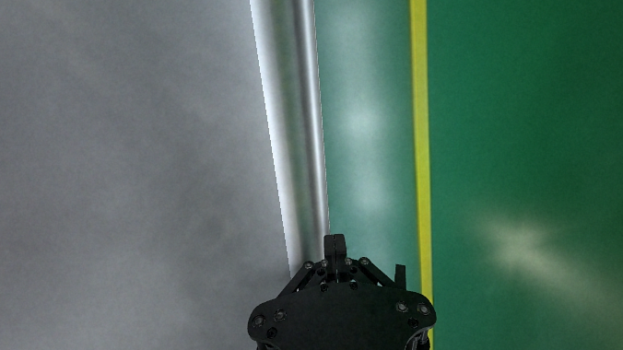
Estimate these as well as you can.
Looking at this photo, what's the depth of the surface at <309, 86>?
A: 0.022 meters
B: 0.153 meters
C: 0.041 meters
D: 0.080 meters

B

The surface at <426, 227> is how far from the surface at <470, 196>?
A: 0.073 meters
B: 0.602 meters
C: 0.147 meters
D: 0.297 meters

A

Okay, the surface at <470, 196> versus the surface at <88, 78>: which one's closer to the camera?
A: the surface at <88, 78>
B: the surface at <470, 196>

A

What's the camera depth reading for the surface at <287, 40>?
A: 0.121 meters
B: 0.260 meters

A

Can you measure the surface at <287, 40> to the surface at <0, 203>?
A: 0.035 meters
B: 0.076 meters
C: 0.016 meters
D: 0.166 meters

D

Tell me which of the surface at <426, 227> and the surface at <0, 203> sits nearer to the lens.
A: the surface at <0, 203>
B: the surface at <426, 227>

A

Say the depth of the surface at <484, 153>.
A: 0.260 meters
B: 0.469 meters

A

